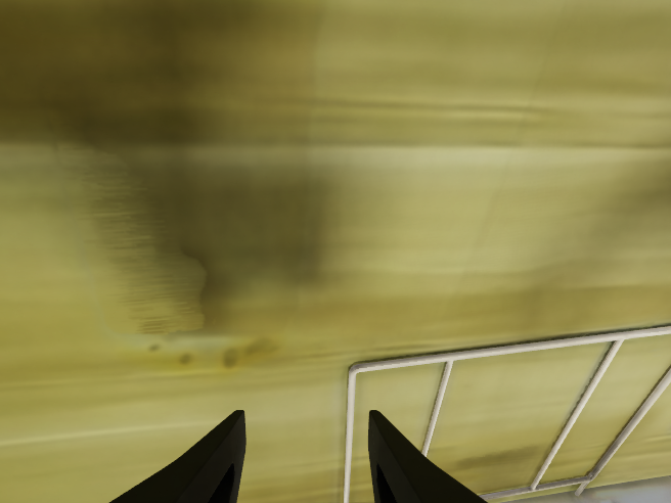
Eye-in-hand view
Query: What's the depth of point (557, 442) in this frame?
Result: 289 mm
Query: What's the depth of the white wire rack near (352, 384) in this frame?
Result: 199 mm
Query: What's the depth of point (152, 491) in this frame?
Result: 58 mm
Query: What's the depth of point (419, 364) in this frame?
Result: 202 mm
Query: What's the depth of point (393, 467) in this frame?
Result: 75 mm
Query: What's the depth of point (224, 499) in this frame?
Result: 85 mm
